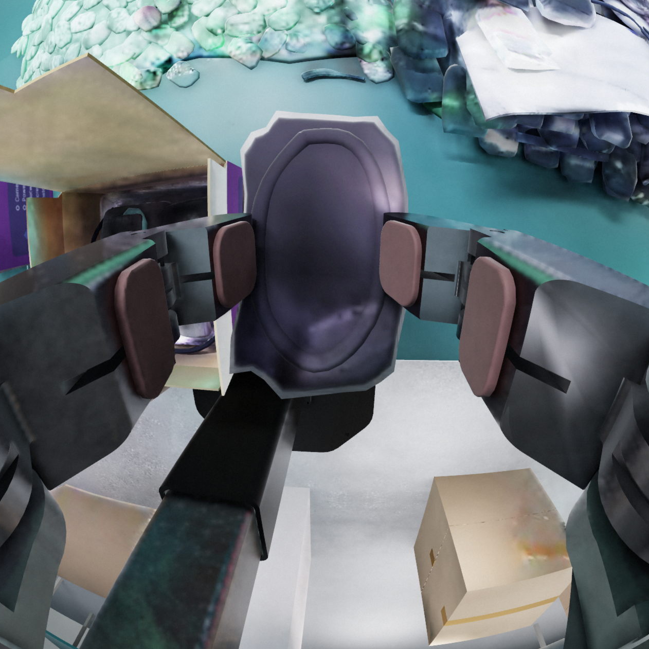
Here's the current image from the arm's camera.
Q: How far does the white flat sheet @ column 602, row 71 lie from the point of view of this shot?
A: Approx. 0.152 meters
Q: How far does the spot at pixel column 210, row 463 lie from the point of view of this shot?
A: Approx. 0.432 meters
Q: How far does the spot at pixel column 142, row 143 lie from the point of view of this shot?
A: Approx. 0.167 meters
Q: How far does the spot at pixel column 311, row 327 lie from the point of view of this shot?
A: Approx. 0.149 meters
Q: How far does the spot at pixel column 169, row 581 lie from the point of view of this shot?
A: Approx. 0.250 meters
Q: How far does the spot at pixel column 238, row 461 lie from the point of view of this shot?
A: Approx. 0.442 meters
